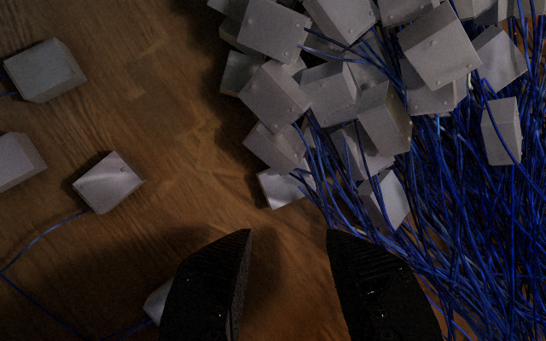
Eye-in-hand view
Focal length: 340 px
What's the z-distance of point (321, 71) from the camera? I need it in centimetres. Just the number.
19
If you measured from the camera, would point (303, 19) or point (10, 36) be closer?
point (303, 19)
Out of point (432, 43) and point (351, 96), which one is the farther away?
point (351, 96)
